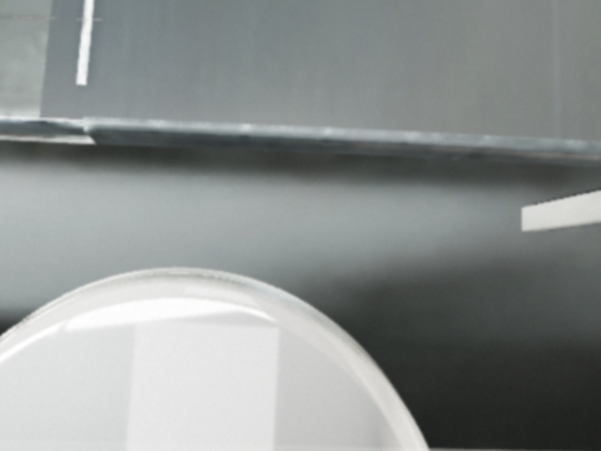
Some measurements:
the spot at column 444, row 224 depth: 266 mm
distance the spot at column 444, row 224 to the spot at column 559, row 349: 84 mm
distance camera to the spot at column 538, row 335: 267 mm
camera range to the spot at column 538, row 198: 274 mm
depth to the spot at column 247, row 237: 249 mm
the spot at column 323, row 225 z-depth: 256 mm
camera depth of the spot at column 559, row 349: 268 mm
depth to the spot at column 477, row 322: 263 mm
